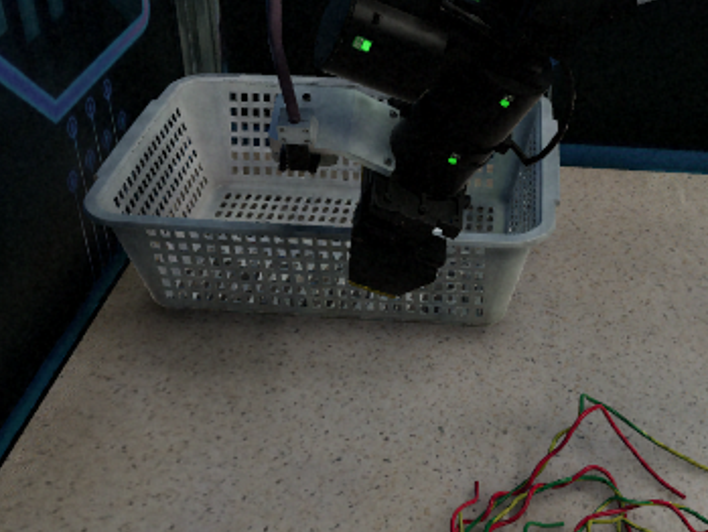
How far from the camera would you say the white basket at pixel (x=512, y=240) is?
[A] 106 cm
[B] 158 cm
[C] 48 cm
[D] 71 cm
D
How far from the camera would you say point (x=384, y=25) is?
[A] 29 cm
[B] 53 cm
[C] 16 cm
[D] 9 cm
B
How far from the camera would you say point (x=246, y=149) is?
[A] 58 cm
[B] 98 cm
B
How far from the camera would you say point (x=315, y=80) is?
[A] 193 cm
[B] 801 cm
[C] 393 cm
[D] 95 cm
D
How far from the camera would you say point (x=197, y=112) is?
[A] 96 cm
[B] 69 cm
A
